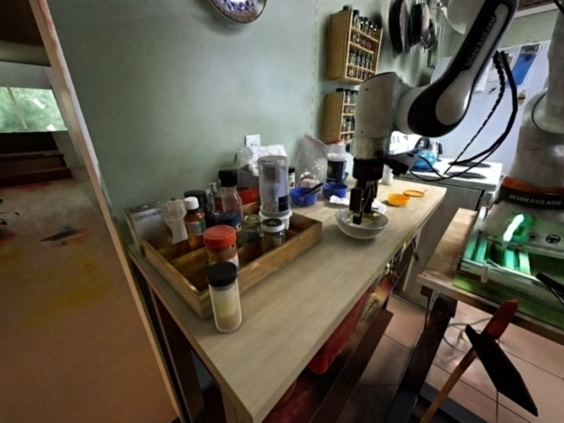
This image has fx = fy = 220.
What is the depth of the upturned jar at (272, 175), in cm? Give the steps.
Real span: about 15.1 cm
Endpoints: (272, 155), (274, 212)
Span in pixels = sqrt((274 - 272)^2 + (212 - 155)^2) = 57 px
Distance from the camera = focal length * real span / span in pixels = 220 * 15.1 / 57 = 58.3 cm
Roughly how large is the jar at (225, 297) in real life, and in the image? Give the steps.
Real span: about 11.2 cm
Endpoints: (219, 261), (231, 331)
Span in pixels = sqrt((231 - 219)^2 + (331 - 261)^2) = 71 px
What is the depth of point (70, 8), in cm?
40.6
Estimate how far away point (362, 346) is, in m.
1.106
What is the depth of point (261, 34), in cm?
71.3
